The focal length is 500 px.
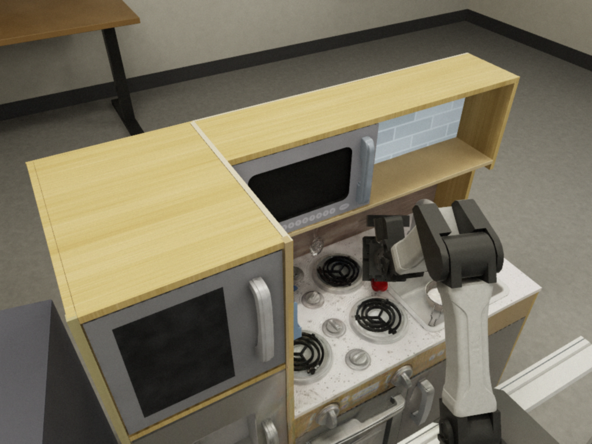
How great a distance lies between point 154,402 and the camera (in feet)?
2.419

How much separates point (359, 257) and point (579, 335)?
1.102 metres

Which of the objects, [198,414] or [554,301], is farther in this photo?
[554,301]

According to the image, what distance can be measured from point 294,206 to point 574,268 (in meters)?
1.672

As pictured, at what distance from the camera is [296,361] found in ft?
3.439

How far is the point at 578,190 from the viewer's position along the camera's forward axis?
101.43 inches

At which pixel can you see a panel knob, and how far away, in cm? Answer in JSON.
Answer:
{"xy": [327, 420], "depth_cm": 102.3}

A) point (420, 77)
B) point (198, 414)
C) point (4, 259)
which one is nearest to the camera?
point (198, 414)

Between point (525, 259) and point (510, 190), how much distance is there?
20.35 inches

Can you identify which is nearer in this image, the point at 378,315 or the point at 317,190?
the point at 317,190

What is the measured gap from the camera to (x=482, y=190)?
8.460ft

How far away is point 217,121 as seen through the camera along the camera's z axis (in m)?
0.940

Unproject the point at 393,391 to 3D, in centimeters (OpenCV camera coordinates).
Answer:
(22.1, 38.2, 113.7)

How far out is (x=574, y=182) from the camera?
2628mm

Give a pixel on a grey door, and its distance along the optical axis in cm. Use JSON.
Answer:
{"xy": [147, 384], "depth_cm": 70.6}

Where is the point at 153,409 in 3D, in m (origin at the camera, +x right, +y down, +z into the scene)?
(-0.211, 0.277, 0.746)

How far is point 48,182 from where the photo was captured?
78.8 cm

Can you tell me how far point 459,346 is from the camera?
2.336 ft

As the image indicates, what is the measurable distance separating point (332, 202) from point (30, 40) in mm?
1941
